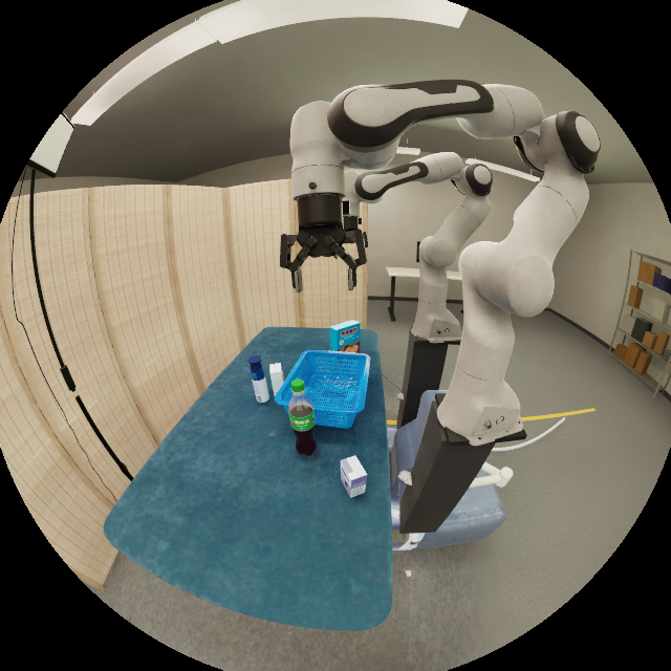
How much depth separates the spot at (x=485, y=129) from the spot at (x=372, y=181)? about 41.1cm
What distance is the drink bottle near (x=300, y=410) from the camera at? about 53.9cm
closest to cam between the blue basket near (x=281, y=393) and the spot at (x=540, y=279)? the spot at (x=540, y=279)
What's the distance between the drink bottle near (x=300, y=410) and the spot at (x=288, y=246)? about 35.5cm
Can you tell me which is farther away, the spot at (x=504, y=385) or the spot at (x=534, y=300)? the spot at (x=504, y=385)
what depth is the spot at (x=386, y=88) at about 18.5cm
Please compute the straight-line distance between the spot at (x=372, y=181) and the blue basket near (x=281, y=393). about 71.6cm
Depth of the spot at (x=288, y=246) from the viewer? about 40.2cm
